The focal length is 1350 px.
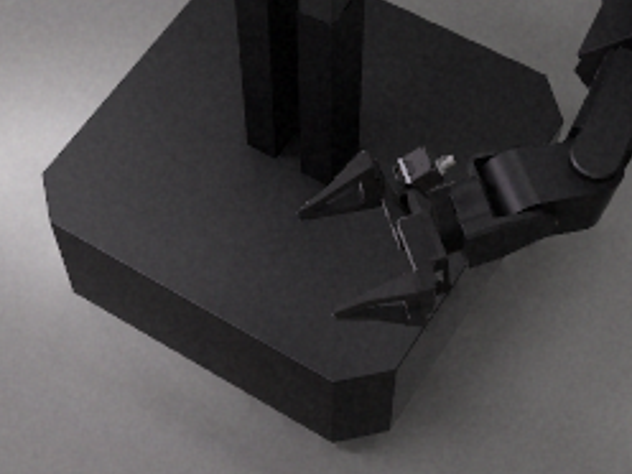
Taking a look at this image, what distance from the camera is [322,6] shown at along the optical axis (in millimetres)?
1646

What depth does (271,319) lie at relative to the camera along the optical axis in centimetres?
185.0

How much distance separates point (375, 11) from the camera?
83.95 inches

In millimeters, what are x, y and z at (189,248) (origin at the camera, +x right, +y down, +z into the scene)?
(-179, 16, 1910)

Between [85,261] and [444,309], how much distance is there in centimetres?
53.1

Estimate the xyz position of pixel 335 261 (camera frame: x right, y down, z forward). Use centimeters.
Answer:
(2.7, 3.4, 189.8)

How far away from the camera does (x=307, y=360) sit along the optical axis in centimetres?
181.7

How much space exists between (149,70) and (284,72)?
0.305 meters

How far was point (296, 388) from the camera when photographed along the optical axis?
1890mm

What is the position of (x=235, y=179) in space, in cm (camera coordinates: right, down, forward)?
(-11.7, -8.3, 197.1)

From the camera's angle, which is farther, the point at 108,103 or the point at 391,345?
the point at 108,103

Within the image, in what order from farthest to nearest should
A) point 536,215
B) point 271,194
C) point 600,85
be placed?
point 271,194 → point 600,85 → point 536,215

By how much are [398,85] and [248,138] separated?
24.8 centimetres

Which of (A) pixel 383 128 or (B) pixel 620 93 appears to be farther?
(A) pixel 383 128

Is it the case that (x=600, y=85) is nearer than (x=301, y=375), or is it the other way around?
(x=600, y=85)

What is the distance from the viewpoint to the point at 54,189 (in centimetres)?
196.4

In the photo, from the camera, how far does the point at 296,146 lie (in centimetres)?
200.0

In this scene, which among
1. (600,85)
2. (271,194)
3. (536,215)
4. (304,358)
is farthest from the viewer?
(271,194)

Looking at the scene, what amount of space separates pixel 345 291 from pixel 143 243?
0.297 meters

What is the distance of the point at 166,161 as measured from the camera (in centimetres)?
198.8

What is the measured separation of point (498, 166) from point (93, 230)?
92.0cm

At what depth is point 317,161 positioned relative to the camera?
1.927m

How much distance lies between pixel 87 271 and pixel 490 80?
0.669 metres
